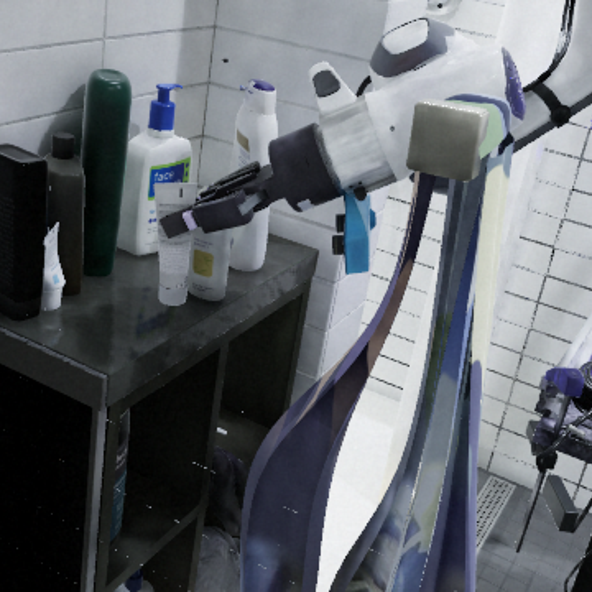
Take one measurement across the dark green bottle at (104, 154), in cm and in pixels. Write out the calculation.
Physical size ≈ 20.7 cm
Edges: (97, 256), (110, 69)
Size in the image = √((110 − 97)² + (256 − 69)²) = 187 px
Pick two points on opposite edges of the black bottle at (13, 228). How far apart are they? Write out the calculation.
Physical size ≈ 17.5 cm
Edges: (11, 320), (15, 146)
Size in the image = √((15 − 11)² + (320 − 146)²) = 174 px
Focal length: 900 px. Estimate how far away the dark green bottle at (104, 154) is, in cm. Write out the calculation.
Depth = focal length × physical size ÷ size in the image = 900 × 20.7 ÷ 187 = 99.6 cm
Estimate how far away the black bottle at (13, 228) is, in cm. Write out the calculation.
Depth = focal length × physical size ÷ size in the image = 900 × 17.5 ÷ 174 = 90.5 cm
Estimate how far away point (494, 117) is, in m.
0.62
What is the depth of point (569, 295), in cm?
217.7
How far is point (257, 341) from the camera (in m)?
1.28
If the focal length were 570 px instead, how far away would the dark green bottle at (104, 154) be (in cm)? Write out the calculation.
Depth = focal length × physical size ÷ size in the image = 570 × 20.7 ÷ 187 = 63.1 cm
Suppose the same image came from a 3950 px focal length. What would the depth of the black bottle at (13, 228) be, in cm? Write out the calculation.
Depth = focal length × physical size ÷ size in the image = 3950 × 17.5 ÷ 174 = 397.3 cm
